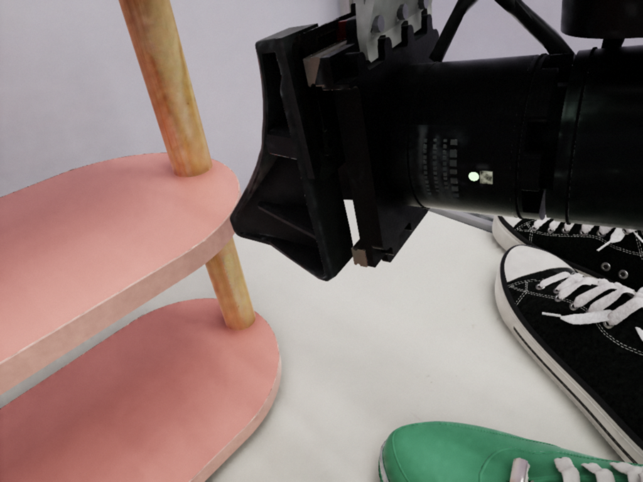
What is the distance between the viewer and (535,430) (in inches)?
13.35

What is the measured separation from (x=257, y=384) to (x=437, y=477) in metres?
0.164

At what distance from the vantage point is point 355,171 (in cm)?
16.0

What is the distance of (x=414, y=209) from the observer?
19.5 cm

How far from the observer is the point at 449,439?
0.283 metres

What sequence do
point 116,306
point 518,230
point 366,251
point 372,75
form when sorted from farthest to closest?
1. point 518,230
2. point 116,306
3. point 366,251
4. point 372,75

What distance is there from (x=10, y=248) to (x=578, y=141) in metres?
0.298

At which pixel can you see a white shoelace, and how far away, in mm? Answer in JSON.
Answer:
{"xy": [585, 319], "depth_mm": 343}

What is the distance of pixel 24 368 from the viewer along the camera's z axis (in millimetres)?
195

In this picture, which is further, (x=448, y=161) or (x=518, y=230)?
(x=518, y=230)

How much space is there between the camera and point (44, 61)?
409 millimetres

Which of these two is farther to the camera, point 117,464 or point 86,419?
point 86,419

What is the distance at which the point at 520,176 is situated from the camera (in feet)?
0.449

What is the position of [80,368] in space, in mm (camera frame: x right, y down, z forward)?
(-220, 117, 394)

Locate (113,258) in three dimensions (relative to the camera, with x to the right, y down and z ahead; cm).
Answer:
(-11.7, 1.0, 24.4)

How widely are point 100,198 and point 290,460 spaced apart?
0.243 m

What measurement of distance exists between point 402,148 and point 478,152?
0.027 metres

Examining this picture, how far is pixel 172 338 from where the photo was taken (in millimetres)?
415
